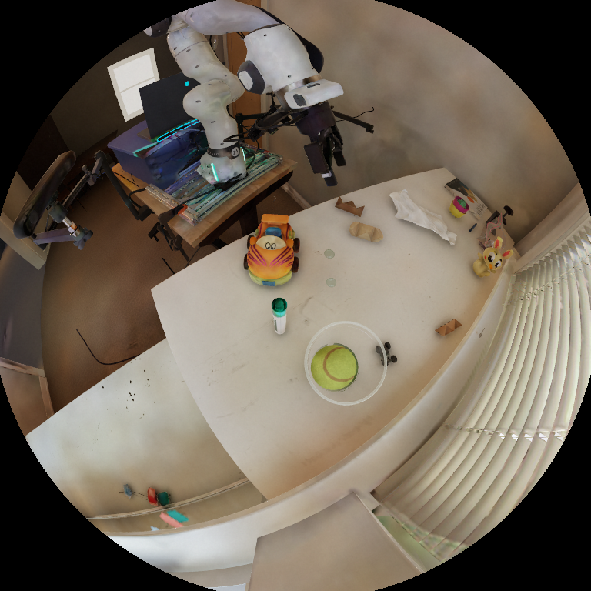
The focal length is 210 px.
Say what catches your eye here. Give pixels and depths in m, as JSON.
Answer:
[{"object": "orange toy car", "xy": [269, 265], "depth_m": 0.328}, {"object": "green ball", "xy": [336, 365], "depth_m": 0.253}, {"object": "white paper towel", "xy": [421, 218], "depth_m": 0.436}, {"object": "yellow bunny toy", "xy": [482, 268], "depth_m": 0.388}, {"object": "clear plastic container", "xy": [362, 384], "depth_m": 0.242}, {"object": "book", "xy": [455, 191], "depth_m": 0.549}]

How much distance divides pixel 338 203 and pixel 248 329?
0.341 meters

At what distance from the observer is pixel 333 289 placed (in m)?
0.373

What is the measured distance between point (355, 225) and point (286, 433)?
1.334 feet

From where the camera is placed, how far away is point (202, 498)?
1.109ft

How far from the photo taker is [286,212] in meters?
1.892

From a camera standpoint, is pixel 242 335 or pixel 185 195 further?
pixel 185 195

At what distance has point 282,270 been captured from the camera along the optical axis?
0.332 metres

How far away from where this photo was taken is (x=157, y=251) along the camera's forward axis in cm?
165.7

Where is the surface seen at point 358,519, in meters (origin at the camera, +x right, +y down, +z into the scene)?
(0.066, 0.234, 0.122)

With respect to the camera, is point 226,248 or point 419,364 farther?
point 226,248

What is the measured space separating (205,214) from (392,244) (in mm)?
617

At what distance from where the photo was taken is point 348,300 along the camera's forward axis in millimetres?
367

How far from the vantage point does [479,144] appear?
0.441m

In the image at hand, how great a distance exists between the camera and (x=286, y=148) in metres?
1.591

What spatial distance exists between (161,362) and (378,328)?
56.3 cm

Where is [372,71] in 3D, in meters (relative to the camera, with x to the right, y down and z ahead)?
(0.383, -1.107, 0.564)

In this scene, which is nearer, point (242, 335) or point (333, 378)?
point (333, 378)
